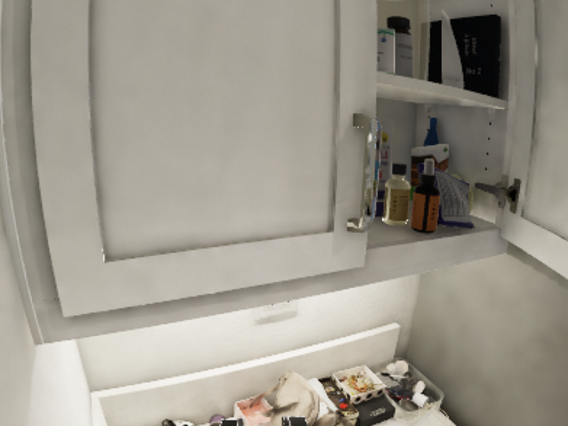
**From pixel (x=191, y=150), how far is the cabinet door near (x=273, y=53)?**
14.1 cm

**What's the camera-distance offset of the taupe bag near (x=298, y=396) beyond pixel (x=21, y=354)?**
46.5 cm

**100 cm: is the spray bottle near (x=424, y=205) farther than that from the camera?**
nope

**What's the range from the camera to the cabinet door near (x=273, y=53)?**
40.3 cm

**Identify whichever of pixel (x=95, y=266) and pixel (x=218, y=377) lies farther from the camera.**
pixel (x=218, y=377)

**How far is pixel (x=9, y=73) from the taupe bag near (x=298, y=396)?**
77.6 cm

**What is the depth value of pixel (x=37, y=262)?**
35.2 cm

